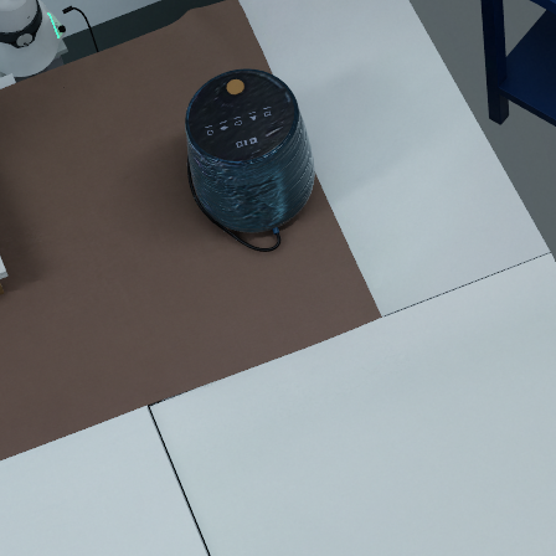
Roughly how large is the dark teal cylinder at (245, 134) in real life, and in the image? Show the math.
Real span ~ 31.3 cm
Opposite edges: (233, 70), (265, 230)
Span in the image = sqrt((265 - 233)**2 + (230 - 70)**2) = 163 px
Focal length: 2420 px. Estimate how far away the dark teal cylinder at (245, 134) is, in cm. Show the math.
Distance = focal length * real span / span in the image = 2420 * 31.3 / 163 = 464.7 cm
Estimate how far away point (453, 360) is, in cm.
444.1
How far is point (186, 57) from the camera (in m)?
4.86
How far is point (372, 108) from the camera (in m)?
4.74
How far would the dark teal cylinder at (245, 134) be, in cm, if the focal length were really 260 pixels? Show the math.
Distance = focal length * real span / span in the image = 260 * 31.3 / 163 = 49.9 cm
